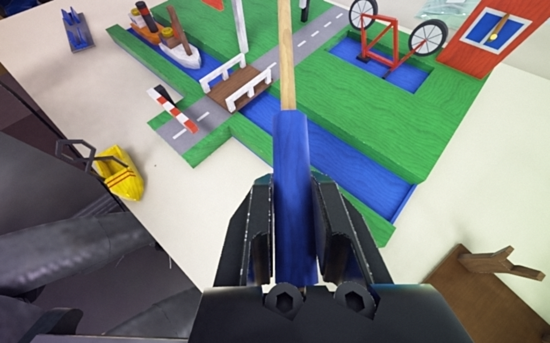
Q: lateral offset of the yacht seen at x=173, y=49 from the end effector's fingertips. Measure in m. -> left: 0.19 m
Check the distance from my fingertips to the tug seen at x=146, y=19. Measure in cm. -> 44 cm
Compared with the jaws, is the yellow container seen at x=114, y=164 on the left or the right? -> left
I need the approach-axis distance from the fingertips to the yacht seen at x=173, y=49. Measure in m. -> 0.32 m
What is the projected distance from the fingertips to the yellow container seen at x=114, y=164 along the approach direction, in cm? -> 14 cm
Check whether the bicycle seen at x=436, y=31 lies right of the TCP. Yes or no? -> yes
